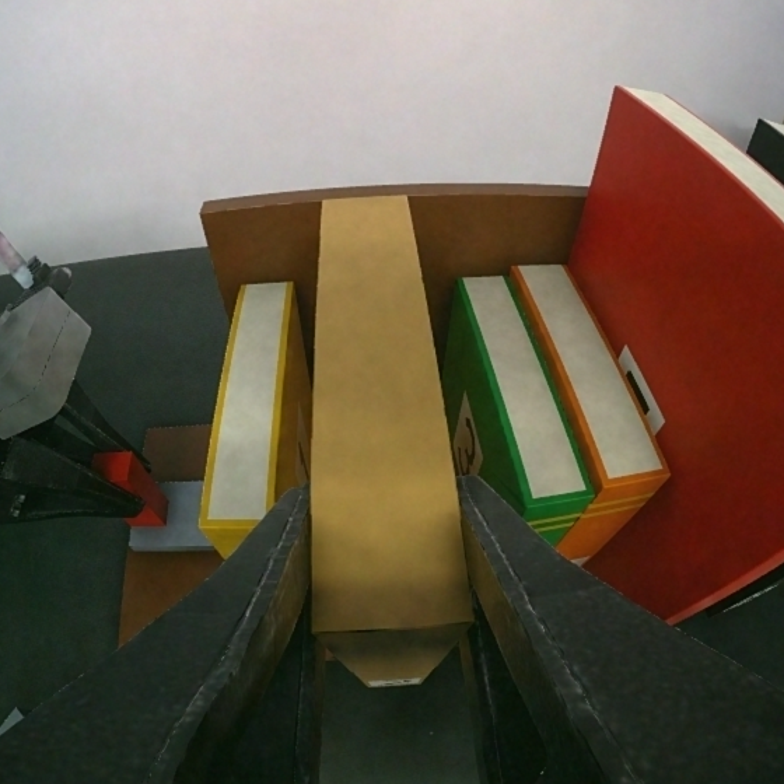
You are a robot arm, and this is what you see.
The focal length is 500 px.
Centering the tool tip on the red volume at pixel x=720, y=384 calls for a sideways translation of 0.098 metres right.
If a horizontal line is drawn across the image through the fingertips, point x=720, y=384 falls above it.
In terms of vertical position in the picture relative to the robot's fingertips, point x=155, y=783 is further down.
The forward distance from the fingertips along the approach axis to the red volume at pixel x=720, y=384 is 0.031 metres.
